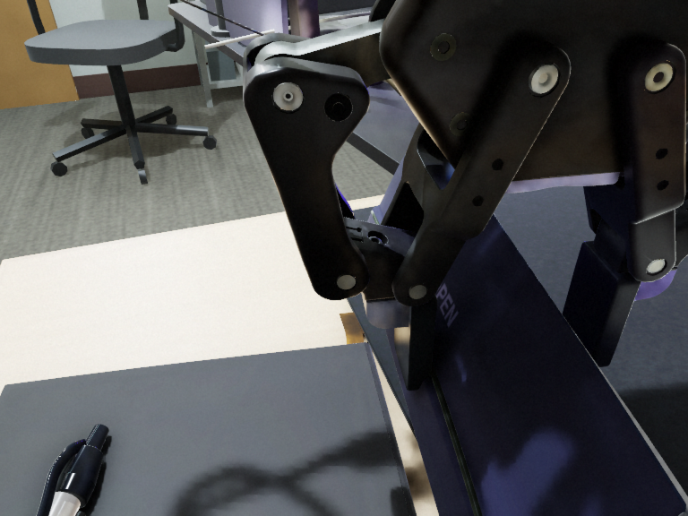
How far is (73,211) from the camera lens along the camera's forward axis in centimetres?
190.0

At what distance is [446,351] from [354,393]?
0.062 m

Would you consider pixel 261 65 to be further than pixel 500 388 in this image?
No

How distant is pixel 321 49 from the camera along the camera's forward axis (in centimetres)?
10.9

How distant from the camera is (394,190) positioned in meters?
0.228

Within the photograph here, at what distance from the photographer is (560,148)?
12.1 centimetres

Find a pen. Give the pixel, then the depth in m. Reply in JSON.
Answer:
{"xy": [72, 477], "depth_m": 0.172}

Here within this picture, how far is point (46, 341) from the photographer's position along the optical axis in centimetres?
26.4

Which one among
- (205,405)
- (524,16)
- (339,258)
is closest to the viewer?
(524,16)

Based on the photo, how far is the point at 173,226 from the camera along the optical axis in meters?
1.802

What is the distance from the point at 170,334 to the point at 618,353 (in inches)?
8.19

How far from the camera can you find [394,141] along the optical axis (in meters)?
0.529

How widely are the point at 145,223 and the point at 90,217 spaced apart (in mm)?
212

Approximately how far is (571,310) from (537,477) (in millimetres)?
77

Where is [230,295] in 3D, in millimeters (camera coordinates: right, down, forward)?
(-60, 20, 289)

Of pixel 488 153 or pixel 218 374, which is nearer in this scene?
pixel 488 153

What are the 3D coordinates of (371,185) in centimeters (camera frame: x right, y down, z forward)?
(10.1, -26.5, 200.0)

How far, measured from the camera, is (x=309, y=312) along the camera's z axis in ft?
0.905
